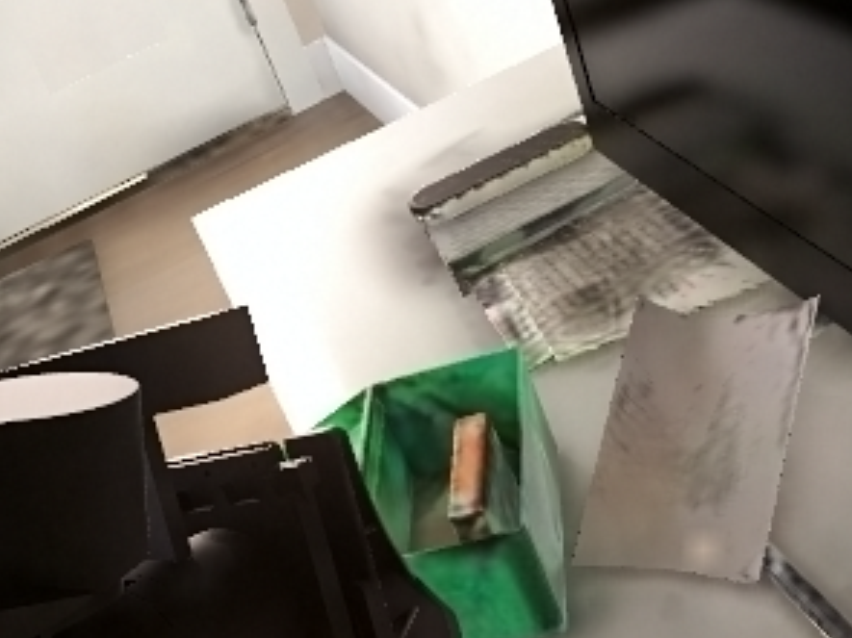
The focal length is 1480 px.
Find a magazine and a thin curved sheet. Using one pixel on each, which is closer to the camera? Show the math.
Magazine: at (506, 298), depth ~ 89.9 cm
Thin curved sheet: at (688, 451), depth ~ 70.2 cm
Comparison: 70.2 < 89.9
Closer: thin curved sheet
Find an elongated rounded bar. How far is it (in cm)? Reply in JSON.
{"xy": [503, 163], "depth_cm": 100.2}
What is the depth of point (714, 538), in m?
0.652
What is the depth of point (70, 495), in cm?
38.6
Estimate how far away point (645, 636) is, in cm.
63.0
